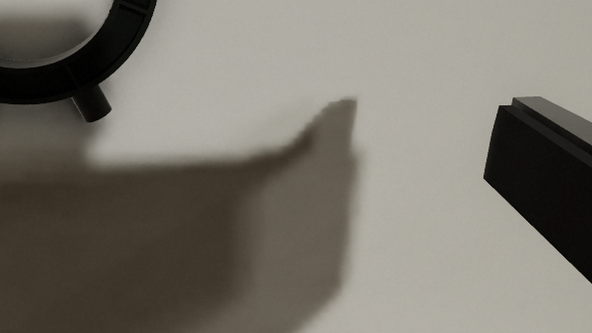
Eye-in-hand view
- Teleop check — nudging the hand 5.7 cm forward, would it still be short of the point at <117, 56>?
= No.
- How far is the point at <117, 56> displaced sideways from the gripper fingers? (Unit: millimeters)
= left: 22
